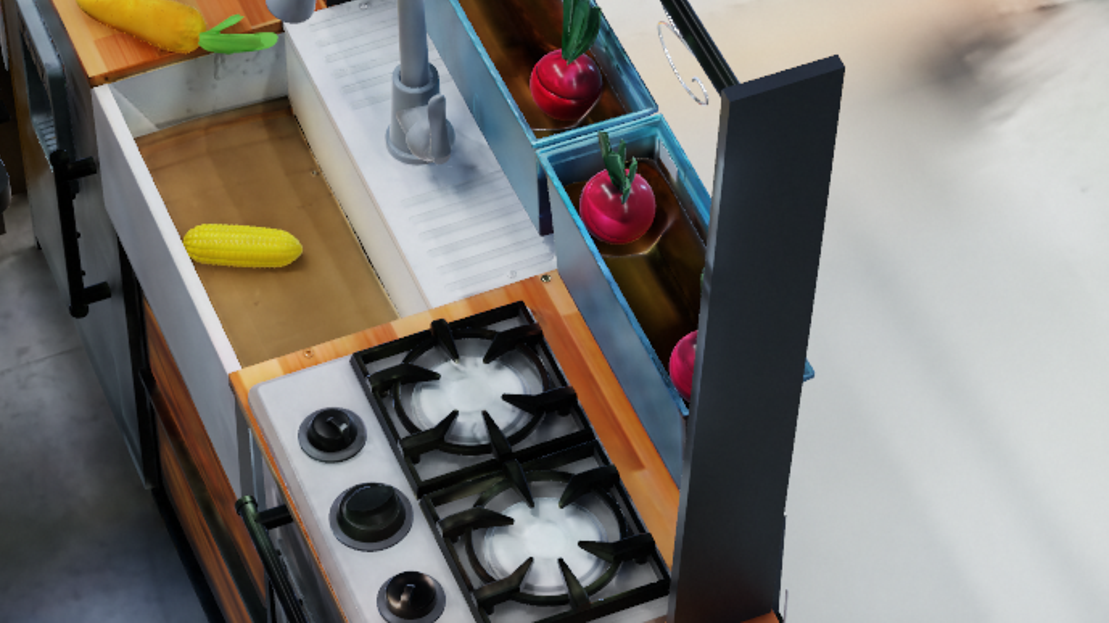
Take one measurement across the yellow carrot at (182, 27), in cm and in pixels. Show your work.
True span ≈ 16.3 cm
Opposite edges: (77, 3), (268, 47)
Span in pixels = √((268 - 77)² + (47 - 3)²) = 196 px
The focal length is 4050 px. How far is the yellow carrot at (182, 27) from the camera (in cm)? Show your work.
Depth = focal length · true span / span in pixels = 4050 · 16.3 / 196 = 336.8 cm
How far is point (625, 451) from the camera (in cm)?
291.9
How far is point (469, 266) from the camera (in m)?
3.04
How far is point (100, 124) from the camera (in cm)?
319.6
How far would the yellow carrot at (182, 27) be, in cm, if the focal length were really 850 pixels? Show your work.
Depth = focal length · true span / span in pixels = 850 · 16.3 / 196 = 70.7 cm
